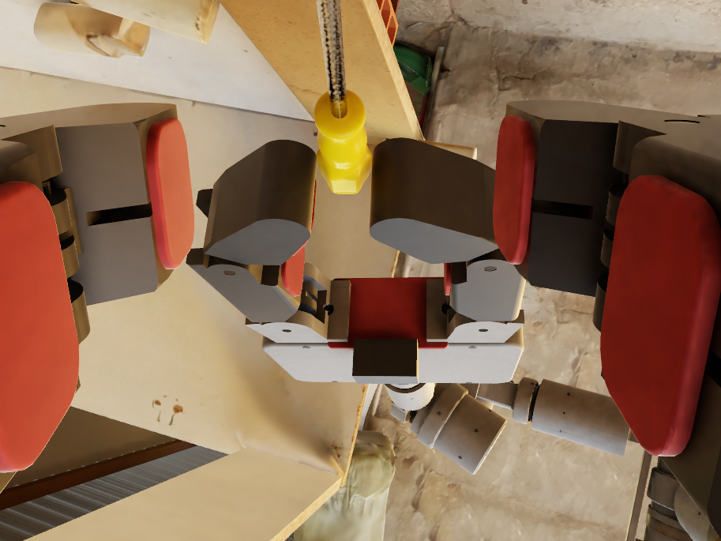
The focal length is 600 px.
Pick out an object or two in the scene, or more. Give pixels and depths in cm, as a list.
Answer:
- yellow screwdriver (346, 172): 24.1 cm

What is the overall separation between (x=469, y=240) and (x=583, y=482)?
1.728 metres

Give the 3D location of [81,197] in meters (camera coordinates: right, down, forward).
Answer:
(-0.057, -0.015, 0.123)

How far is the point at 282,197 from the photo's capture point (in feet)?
0.796

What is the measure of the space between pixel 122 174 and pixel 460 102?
6.380ft

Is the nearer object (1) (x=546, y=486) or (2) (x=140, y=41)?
(2) (x=140, y=41)

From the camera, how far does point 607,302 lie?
92 mm

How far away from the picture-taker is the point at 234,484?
0.657m

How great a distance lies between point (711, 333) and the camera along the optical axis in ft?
0.216

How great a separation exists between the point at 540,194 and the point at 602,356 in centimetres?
4.7

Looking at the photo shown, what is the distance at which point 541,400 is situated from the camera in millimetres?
824

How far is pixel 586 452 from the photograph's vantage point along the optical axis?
5.742 ft

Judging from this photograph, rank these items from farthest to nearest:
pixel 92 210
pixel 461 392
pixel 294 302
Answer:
1. pixel 461 392
2. pixel 294 302
3. pixel 92 210

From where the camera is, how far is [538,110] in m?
0.140

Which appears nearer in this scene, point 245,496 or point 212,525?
point 212,525

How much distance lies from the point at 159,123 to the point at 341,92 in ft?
0.206

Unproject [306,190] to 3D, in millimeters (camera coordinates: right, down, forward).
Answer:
(-23, -33, 250)

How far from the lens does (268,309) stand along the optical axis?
34.0 centimetres
